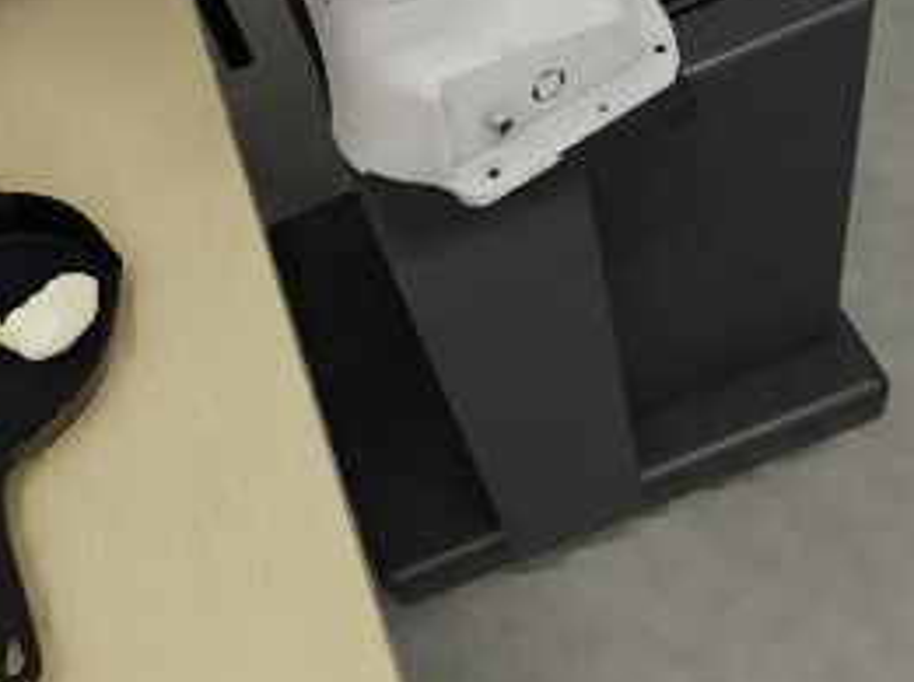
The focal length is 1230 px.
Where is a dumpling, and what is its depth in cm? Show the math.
Location: (33, 330)
Opposite edges: (17, 351), (92, 276)
Size in the image = sqrt((92 - 17)**2 + (351 - 276)**2) = 106 px
Physical size ~ 6.5 cm
Depth = focal length * physical size / size in the image = 1230 * 6.5 / 106 = 75.4 cm
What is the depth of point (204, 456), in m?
0.718
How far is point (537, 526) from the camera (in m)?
1.211
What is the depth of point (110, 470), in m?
0.729
